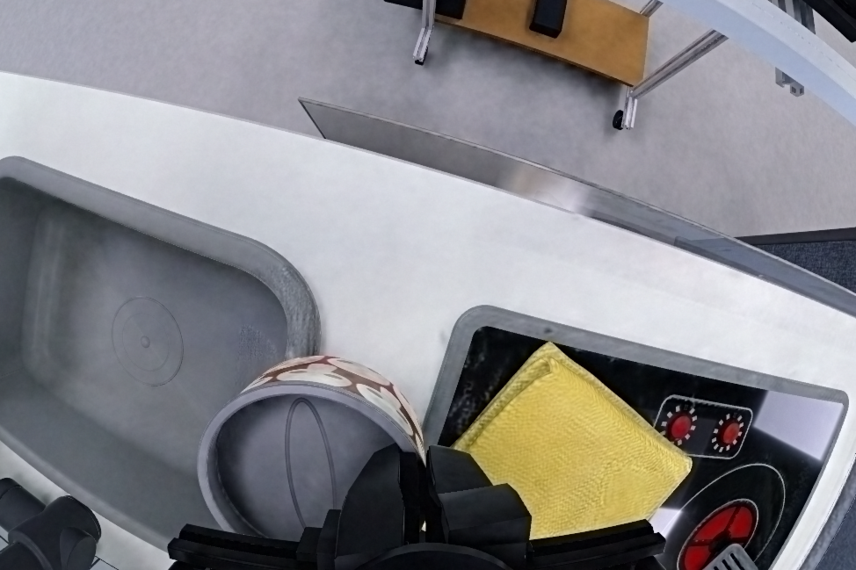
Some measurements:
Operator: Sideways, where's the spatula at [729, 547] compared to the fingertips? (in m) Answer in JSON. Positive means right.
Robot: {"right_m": 0.186}
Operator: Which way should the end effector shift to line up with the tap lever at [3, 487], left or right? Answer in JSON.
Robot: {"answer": "left"}
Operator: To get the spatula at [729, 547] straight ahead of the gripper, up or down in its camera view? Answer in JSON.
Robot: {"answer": "down"}
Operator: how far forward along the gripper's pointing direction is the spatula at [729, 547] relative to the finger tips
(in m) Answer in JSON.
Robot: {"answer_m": 0.061}
